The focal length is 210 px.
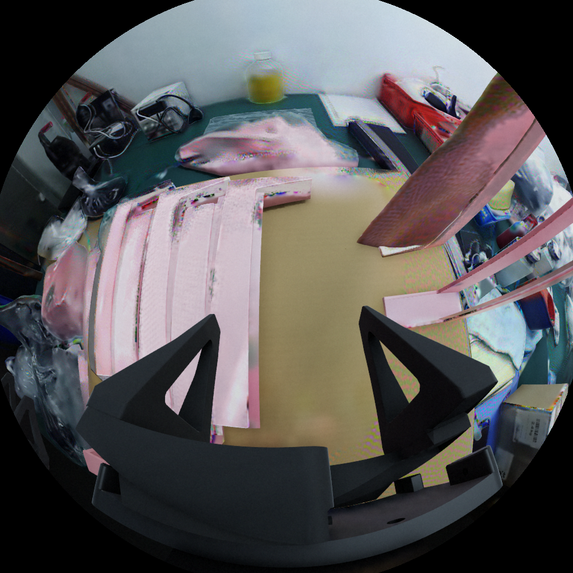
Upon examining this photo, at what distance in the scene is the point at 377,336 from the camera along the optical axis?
3.48 inches

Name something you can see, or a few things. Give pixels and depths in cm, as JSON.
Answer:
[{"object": "yellow liquid bottle", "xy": [269, 86], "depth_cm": 47.6}]

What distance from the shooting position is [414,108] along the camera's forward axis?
0.397m

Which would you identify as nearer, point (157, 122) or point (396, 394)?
point (396, 394)

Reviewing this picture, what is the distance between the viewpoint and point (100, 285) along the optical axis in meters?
0.203

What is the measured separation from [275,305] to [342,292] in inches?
3.03

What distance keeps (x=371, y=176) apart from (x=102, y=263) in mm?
431

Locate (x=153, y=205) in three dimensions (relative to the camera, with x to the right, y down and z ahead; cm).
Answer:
(-22.2, -13.4, 27.7)

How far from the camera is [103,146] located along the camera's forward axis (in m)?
0.462

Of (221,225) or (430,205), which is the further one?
(221,225)

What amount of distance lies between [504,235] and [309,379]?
1.918 ft

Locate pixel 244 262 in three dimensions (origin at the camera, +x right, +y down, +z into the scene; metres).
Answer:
(-0.041, -0.023, 0.201)

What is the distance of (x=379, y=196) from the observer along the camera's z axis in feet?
0.880

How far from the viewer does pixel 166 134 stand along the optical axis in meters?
0.501

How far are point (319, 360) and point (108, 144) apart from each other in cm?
101.4

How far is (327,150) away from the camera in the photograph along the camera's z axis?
0.374 metres

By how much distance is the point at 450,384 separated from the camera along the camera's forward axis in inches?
1.57

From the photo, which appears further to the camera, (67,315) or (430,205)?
(67,315)
